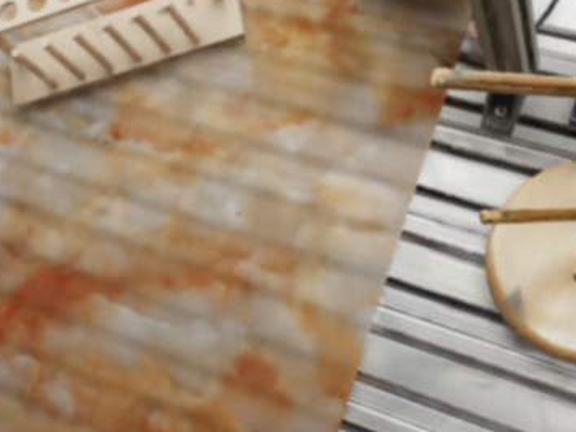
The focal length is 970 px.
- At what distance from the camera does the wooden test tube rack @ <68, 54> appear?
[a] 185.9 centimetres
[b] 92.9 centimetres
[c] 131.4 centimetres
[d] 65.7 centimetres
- b
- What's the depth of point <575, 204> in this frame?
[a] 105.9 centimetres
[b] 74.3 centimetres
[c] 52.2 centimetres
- b
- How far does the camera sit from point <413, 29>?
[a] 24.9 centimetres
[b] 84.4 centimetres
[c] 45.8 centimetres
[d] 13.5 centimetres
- b
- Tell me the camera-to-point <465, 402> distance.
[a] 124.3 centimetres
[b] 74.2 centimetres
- b
